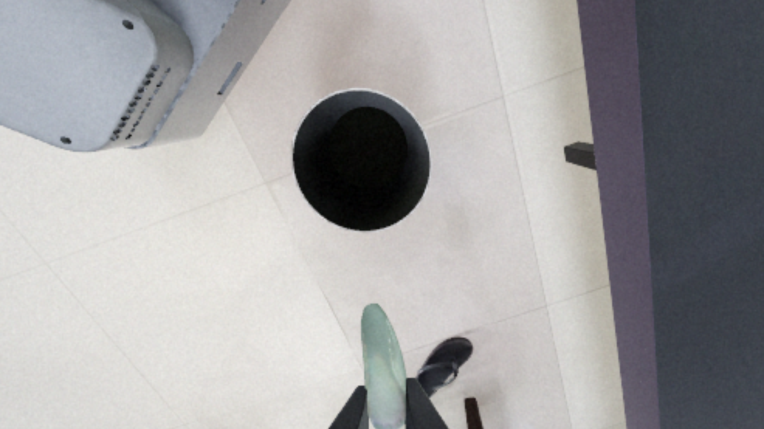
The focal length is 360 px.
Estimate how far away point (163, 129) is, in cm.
60.9
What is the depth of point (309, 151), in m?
0.697
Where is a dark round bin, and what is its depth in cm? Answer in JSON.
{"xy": [355, 157], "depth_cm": 87.4}
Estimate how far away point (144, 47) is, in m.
0.464
